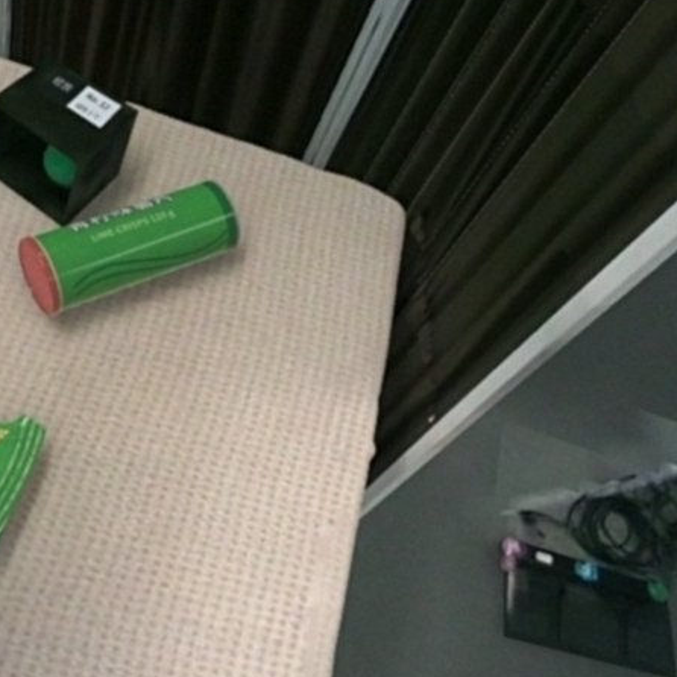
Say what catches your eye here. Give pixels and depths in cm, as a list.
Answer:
- dark rectangular panel (594, 621): 159.1 cm
- green chip can (100, 242): 78.2 cm
- black open box (50, 88): 82.4 cm

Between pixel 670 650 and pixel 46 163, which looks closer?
pixel 46 163

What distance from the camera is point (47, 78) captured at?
2.720 feet

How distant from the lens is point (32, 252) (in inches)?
30.12

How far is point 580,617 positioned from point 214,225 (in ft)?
3.52

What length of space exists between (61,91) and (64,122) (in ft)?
0.12

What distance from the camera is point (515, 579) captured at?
62.31 inches

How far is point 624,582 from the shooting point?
162.9cm

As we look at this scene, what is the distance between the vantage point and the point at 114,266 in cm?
78.9

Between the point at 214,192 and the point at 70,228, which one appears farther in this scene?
the point at 214,192

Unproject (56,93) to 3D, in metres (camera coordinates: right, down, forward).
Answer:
(-0.261, -0.227, 0.823)

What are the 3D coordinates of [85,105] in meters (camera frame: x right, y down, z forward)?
(-0.234, -0.216, 0.827)

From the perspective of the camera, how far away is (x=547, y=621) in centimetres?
156.4

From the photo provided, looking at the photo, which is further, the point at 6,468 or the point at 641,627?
the point at 641,627

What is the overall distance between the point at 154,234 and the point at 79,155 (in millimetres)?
97

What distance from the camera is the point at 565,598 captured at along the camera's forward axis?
5.231 feet

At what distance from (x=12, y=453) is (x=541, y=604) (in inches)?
43.61

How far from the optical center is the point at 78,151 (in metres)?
0.80
